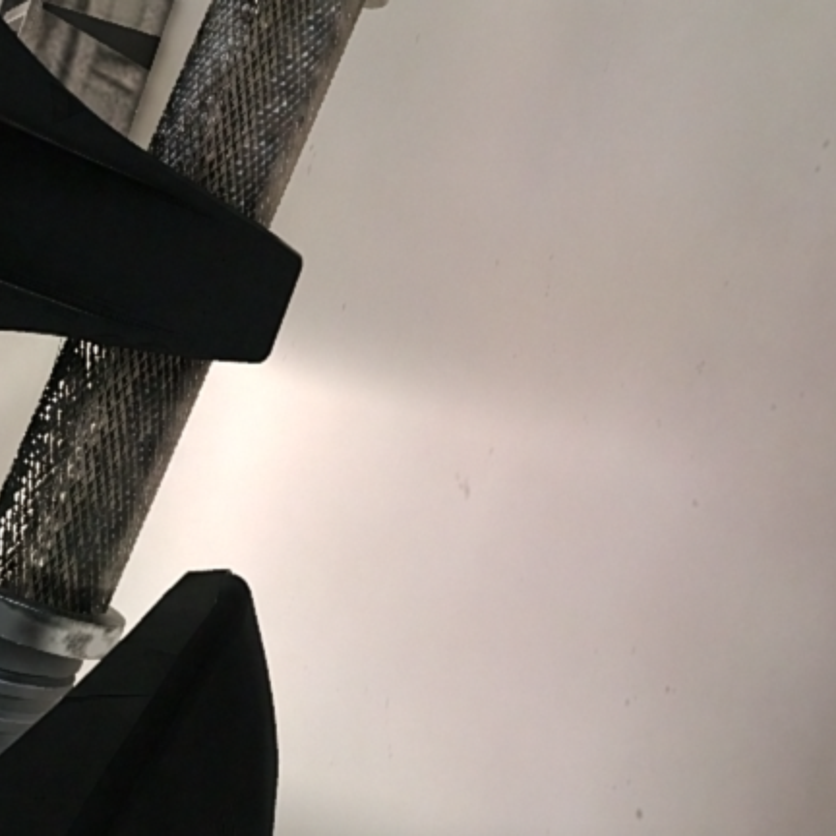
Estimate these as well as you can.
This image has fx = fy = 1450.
How far does the hand have to reach forward to get level with the surface at x=751, y=819?

Still 0.133 meters.

How far is the surface at x=188, y=386 in front of your fingers, counting only the gripper's forward direction?

Roughly 0.133 meters.

To point my fingers straight at the surface at x=751, y=819, up or down in my image?

Down from the camera's view.

Looking at the image, is the surface at x=188, y=386 situated on the gripper's left or right?

I'm going with left.

how far sideways is the surface at x=751, y=819 from the tool tip

Probably 0.043 meters to the right.

